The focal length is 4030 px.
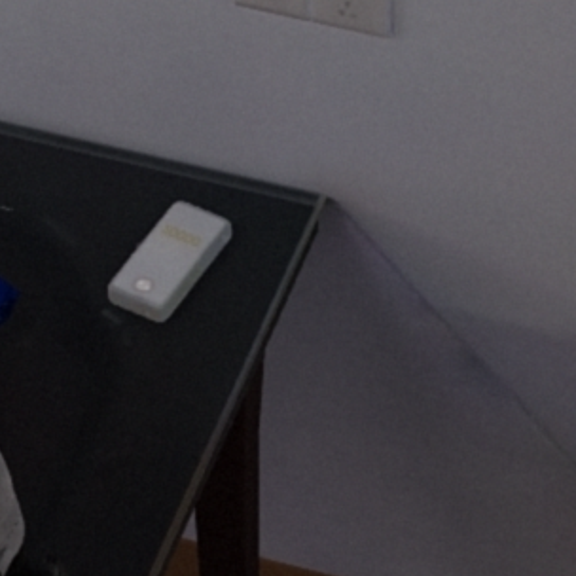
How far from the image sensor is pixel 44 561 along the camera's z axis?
393.6 centimetres

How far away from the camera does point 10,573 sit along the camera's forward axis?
12.772ft

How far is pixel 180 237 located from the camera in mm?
4388

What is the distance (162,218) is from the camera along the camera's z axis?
4410 mm

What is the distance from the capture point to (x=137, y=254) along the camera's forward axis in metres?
4.372

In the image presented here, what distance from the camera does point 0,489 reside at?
3.745 m

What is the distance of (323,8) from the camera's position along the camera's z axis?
4251mm

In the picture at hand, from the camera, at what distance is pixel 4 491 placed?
3756mm

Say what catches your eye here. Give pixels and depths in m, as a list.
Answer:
- white charger block (190,247): 4.379 m

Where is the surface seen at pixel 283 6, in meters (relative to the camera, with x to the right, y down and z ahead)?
(-0.005, -0.298, 4.268)
